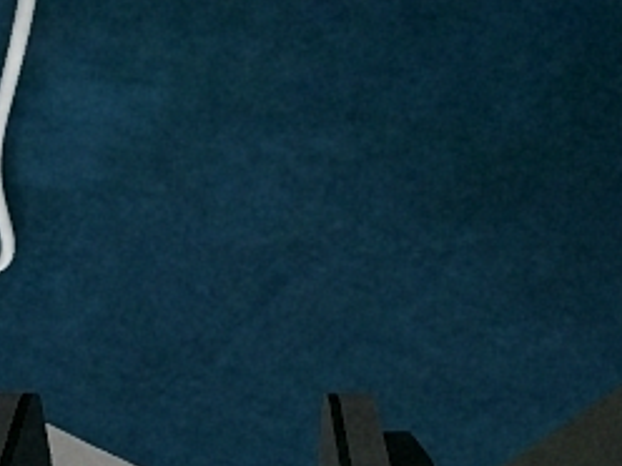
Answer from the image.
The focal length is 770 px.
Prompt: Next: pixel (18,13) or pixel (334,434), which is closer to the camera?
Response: Between pixel (18,13) and pixel (334,434), the one closer to the camera is pixel (334,434).

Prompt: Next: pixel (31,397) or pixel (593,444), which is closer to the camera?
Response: Between pixel (31,397) and pixel (593,444), the one closer to the camera is pixel (31,397).

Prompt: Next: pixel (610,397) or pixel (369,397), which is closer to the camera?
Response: Between pixel (610,397) and pixel (369,397), the one closer to the camera is pixel (369,397).

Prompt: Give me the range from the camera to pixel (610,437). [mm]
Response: Pixel (610,437) appears at a camera distance of 1553 mm.

